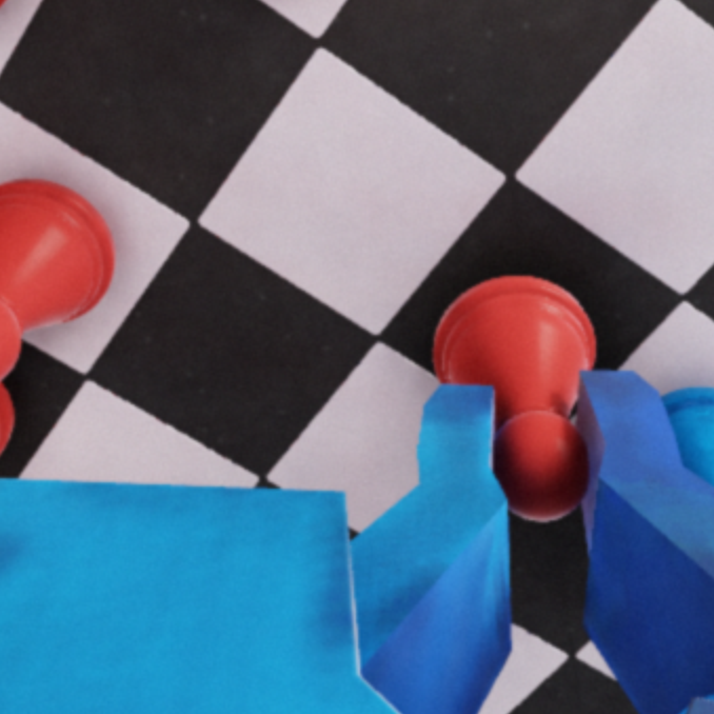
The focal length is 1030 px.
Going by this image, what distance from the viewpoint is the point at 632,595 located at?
0.219ft

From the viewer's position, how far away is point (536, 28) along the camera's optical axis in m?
0.087

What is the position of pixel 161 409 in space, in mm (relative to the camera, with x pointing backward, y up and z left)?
(-111, -5, 21)

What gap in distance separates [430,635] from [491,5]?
0.176ft

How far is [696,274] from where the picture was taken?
99 mm

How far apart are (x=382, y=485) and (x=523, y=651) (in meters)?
0.029

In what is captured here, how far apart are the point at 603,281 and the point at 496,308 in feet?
0.052

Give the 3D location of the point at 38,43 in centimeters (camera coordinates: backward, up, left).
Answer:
(-9.1, 2.8, 2.8)

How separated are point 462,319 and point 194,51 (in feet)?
0.111

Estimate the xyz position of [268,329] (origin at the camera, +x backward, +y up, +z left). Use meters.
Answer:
(-0.105, 0.003, 0.009)

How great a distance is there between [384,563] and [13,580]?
0.027 meters

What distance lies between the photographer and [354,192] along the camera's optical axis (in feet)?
0.316

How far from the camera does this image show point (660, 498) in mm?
65

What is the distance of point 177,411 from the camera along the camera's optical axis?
111mm

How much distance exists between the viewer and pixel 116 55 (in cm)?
9.1

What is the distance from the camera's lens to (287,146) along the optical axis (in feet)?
0.309

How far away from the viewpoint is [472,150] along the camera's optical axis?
94 mm
